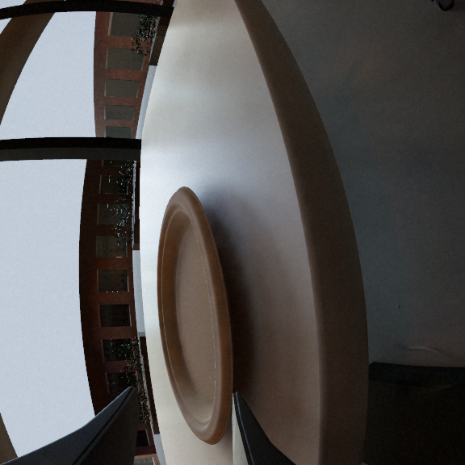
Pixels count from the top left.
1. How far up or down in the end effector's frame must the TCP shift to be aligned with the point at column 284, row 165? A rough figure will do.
In the tool frame, the vertical correction needed to align with the point at column 284, row 165 is 4 inches up.
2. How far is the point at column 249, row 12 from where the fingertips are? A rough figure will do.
I estimate 9 inches.
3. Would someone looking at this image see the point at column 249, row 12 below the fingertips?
No.
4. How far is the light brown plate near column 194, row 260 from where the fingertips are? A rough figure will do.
I estimate 6 inches.
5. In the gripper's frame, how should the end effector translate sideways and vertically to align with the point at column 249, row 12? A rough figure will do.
It's 1 inch right and 9 inches up in the gripper's frame.
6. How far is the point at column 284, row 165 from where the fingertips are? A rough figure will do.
I estimate 4 inches.
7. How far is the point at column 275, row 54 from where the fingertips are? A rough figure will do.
I estimate 7 inches.
